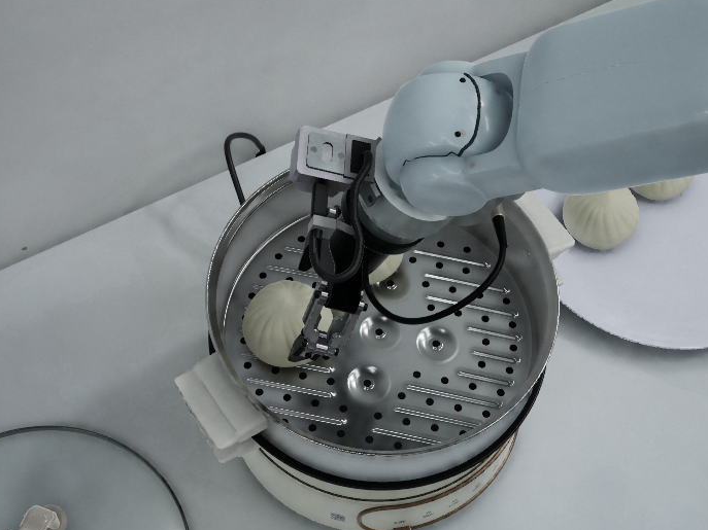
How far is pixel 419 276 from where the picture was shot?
121.8cm

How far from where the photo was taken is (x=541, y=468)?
4.196 feet

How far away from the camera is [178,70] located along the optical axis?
1.29 m

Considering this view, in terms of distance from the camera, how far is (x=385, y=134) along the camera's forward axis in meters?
0.91

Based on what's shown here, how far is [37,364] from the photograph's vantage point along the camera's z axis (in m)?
1.32

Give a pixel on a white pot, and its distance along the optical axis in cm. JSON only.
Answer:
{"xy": [289, 465], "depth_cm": 111.9}

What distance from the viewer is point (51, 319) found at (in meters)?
1.35

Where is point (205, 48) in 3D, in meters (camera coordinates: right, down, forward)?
(-0.142, -0.207, 1.289)

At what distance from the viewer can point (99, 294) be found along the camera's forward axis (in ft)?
4.47

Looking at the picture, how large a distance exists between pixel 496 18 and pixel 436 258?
1.315 ft

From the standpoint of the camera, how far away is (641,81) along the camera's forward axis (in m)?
0.80

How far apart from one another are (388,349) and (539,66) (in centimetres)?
39.1

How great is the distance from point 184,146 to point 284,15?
0.598ft

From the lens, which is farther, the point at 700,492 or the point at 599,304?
the point at 599,304

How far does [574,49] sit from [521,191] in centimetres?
10.3

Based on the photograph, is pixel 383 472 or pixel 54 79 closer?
pixel 383 472

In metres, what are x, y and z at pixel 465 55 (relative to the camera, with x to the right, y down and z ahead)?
(0.127, -0.240, 1.539)

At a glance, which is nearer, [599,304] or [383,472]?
[383,472]
